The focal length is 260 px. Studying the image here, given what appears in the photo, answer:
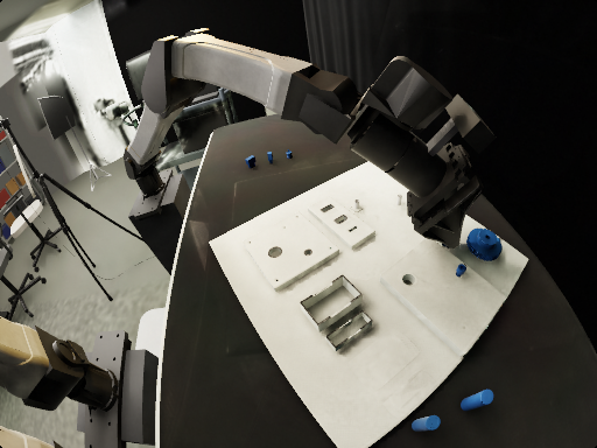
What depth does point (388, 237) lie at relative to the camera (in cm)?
37.7

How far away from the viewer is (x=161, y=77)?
276 mm

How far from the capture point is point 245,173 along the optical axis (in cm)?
59.3

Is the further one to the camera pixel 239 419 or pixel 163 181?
pixel 163 181

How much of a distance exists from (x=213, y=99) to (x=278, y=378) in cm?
154.1

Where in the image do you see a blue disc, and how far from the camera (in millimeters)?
(482, 244), 315 millimeters

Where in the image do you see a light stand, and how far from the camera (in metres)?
[39,179], 0.876 metres

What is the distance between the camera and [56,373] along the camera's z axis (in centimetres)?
13.5

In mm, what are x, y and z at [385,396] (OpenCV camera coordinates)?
(91, 181, 216)

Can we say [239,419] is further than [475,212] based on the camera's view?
No

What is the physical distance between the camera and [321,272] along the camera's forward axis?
1.148 ft

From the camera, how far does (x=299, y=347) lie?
10.83 inches

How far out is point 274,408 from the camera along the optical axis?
228 mm

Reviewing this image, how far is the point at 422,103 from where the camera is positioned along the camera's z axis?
196mm

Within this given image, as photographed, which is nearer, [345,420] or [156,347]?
[345,420]

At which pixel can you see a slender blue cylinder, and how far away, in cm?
(429,424), 15.4 cm

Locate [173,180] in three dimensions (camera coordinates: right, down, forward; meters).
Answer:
(-0.345, -0.120, 0.641)

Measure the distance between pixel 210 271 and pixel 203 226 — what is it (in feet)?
0.382

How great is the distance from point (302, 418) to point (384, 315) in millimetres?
154

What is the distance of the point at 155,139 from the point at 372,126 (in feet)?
1.307
